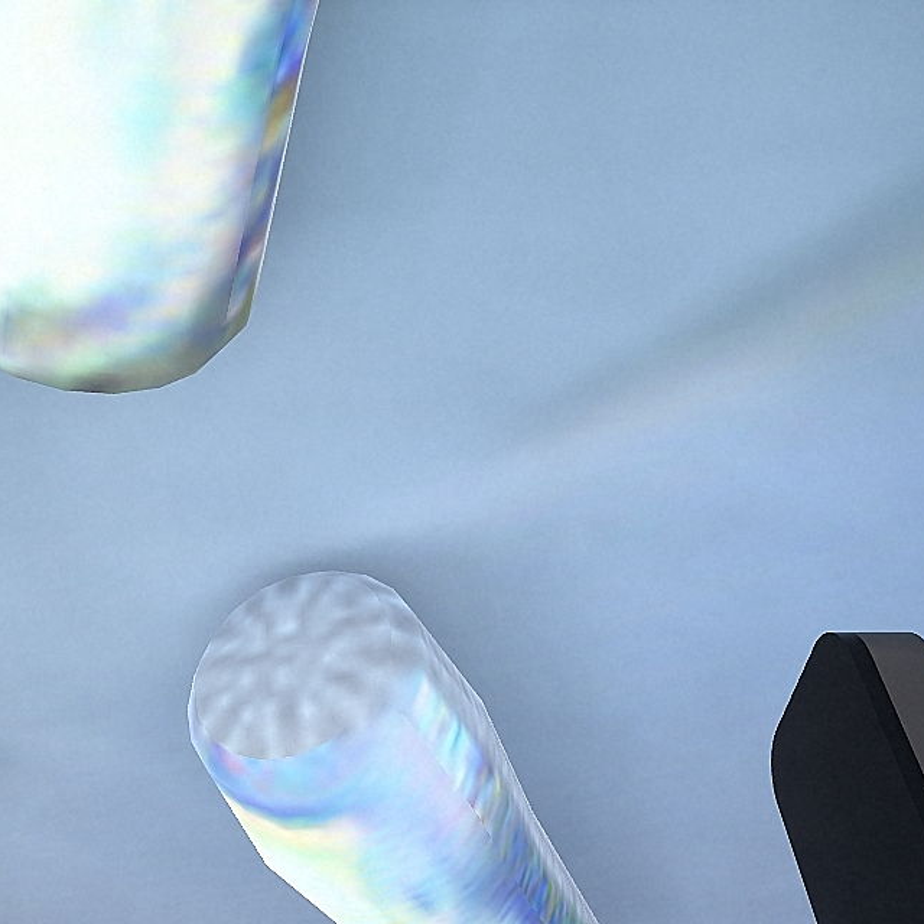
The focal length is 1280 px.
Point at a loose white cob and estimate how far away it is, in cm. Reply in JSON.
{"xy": [364, 716], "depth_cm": 20.7}
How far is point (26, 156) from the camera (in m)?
0.134
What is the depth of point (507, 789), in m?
0.244
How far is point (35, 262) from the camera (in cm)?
14.2
